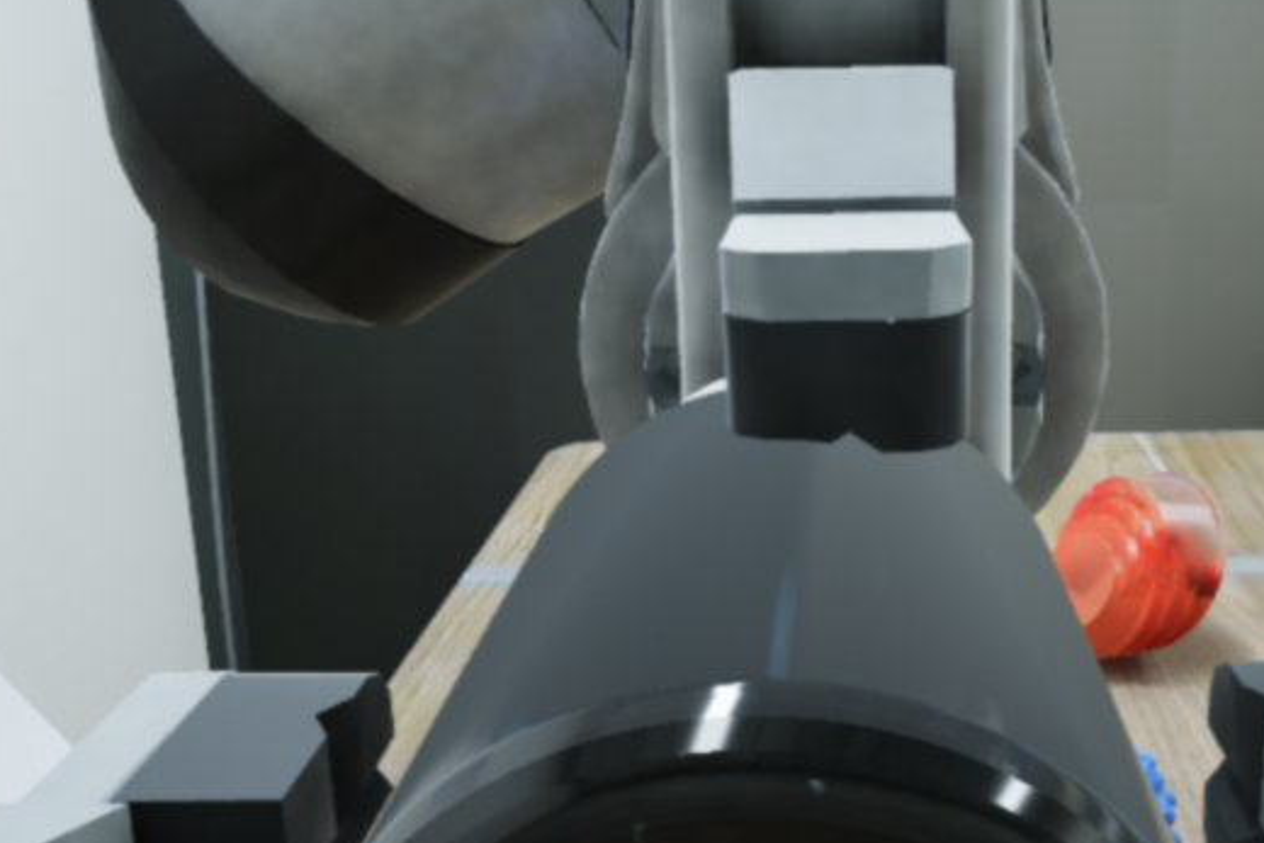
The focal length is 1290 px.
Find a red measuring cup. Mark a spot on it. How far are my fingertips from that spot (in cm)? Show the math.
Where the fingertips would meet: at (802, 749), depth ≈ 9.1 cm
Red measuring cup: at (1133, 550), depth ≈ 54.6 cm
Forward = object depth - fingertip depth = 54.6 - 9.1 = 45.5 cm
Right of the fingertips ≈ 13.2 cm
Down from the fingertips ≈ 8.2 cm
Total distance = sqrt(forward^2 + right^2 + down^2) = sqrt(45.5^2 + 13.2^2 + 8.2^2) = 48.1 cm
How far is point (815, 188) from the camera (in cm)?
10.6
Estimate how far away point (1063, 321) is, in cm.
21.3
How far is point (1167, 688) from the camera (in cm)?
53.8
